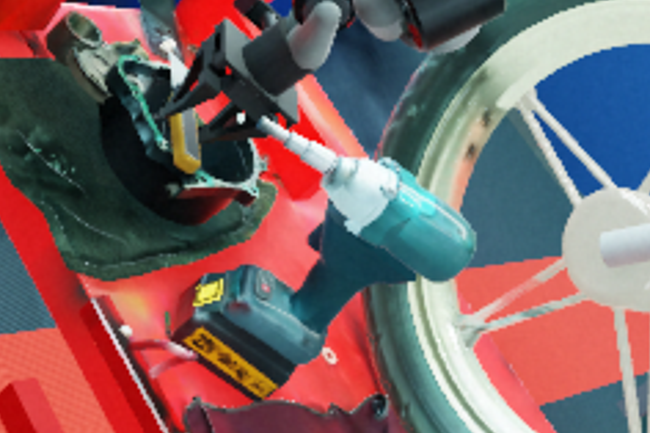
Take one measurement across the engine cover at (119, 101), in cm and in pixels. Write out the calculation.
True size ≈ 23.8 cm
Edge pixels: (45, 35), (228, 200)
Size in the image = √((228 - 45)² + (200 - 35)²) = 246 px
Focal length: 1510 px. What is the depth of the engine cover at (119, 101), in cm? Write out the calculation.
Distance from the camera = focal length · true size / size in the image = 1510 · 23.8 / 246 = 146.1 cm
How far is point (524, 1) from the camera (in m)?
1.463
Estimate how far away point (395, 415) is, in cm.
141.0
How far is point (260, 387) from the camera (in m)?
1.341
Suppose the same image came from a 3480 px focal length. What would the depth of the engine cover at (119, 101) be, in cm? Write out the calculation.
Distance from the camera = focal length · true size / size in the image = 3480 · 23.8 / 246 = 336.7 cm
